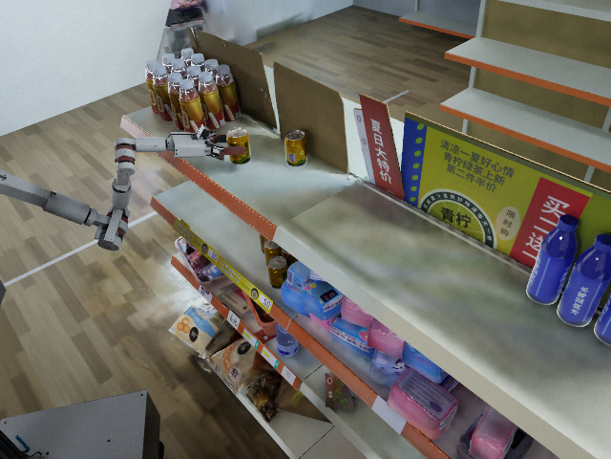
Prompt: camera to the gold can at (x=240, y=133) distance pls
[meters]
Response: 1.40 m

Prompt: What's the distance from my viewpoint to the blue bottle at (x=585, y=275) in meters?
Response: 0.88 m

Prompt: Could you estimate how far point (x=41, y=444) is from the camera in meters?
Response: 1.81 m

